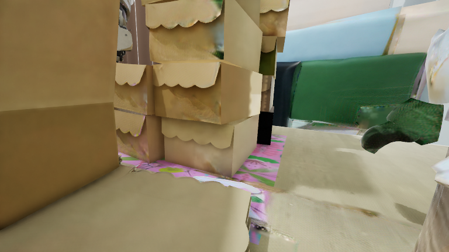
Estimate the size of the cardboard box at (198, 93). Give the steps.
Physical size ≈ 16.8 cm
Opposite edges: (154, 94), (261, 92)
Apparent size = sqrt((261 - 154)^2 + (94 - 92)^2) = 107 px
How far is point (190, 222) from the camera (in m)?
0.12
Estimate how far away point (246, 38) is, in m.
0.24
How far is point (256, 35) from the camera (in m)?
0.28
